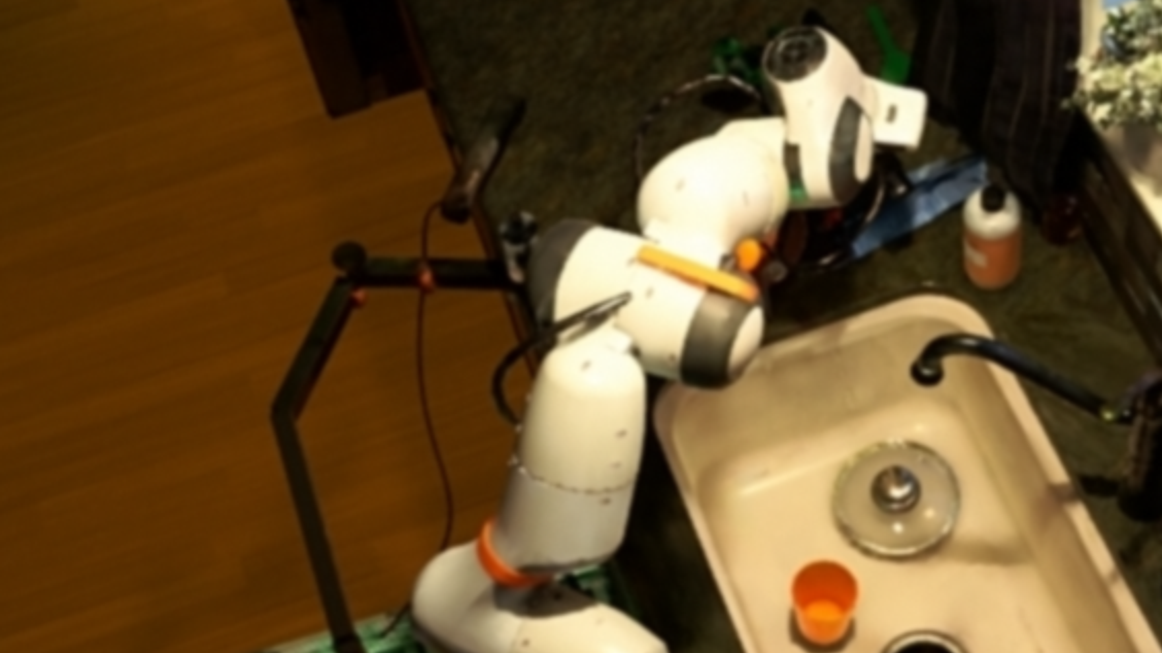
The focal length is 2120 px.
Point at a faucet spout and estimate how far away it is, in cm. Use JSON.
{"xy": [987, 349], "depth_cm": 211.0}
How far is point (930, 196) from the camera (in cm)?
253.6
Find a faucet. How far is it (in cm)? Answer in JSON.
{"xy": [1142, 443], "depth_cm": 216.5}
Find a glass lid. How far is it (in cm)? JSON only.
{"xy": [891, 501], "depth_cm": 252.2}
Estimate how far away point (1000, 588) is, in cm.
249.6
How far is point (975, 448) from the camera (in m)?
2.561
